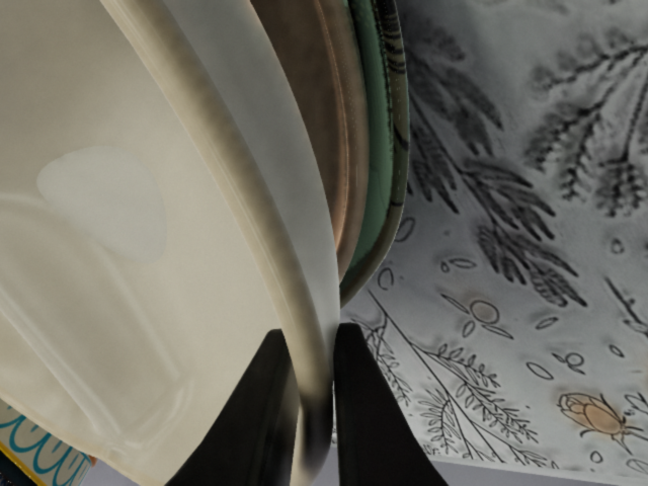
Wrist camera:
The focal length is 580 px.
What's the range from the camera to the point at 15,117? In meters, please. 0.102 m
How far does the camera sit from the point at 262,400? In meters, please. 0.071 m
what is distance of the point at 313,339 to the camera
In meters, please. 0.067 m
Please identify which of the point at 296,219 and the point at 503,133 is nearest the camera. The point at 296,219
